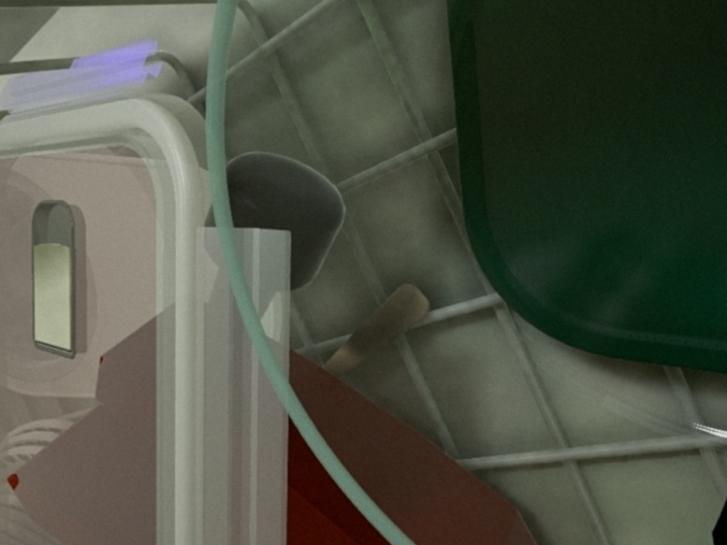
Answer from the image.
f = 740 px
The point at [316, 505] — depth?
179 mm.
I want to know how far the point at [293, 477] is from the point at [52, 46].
189 mm.
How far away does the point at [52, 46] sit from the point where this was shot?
266 mm.
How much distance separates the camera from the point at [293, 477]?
181 mm.
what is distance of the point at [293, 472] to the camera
182 mm.
